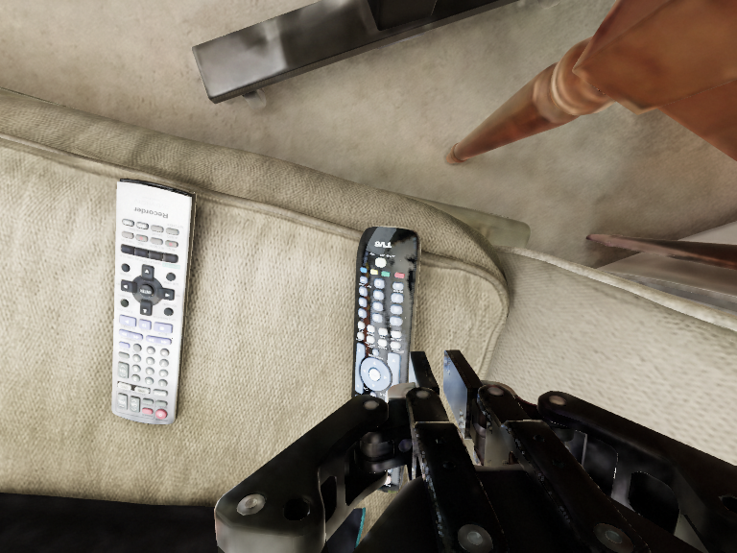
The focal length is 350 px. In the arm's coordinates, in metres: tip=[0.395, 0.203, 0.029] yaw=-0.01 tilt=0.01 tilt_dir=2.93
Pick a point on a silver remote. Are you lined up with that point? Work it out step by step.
Silver remote: pixel (150, 348)
Spot straight below the gripper: (412, 317)
Error right in the picture ≈ -0.196 m
Error up in the picture ≈ -0.032 m
Picture right, in the arm's axes = (cos(yaw), sin(yaw)) = (cos(-0.01), sin(-0.01)) = (1.000, -0.010)
Picture up, in the arm's axes = (-sin(yaw), cos(yaw)) = (0.010, 1.000)
Move = error right × picture right + error up × picture up = -0.196 × (1.000, -0.010) + (-0.032) × (0.010, 1.000) = (-0.196, -0.030) m
Goal = tip + move = (0.395, 0.203) + (-0.196, -0.030) = (0.199, 0.173) m
Length of the move = √((-0.196)² + (-0.030)²) = 0.198 m
Lined up (within 0.02 m)? 0.198 ≥ 0.02, so no
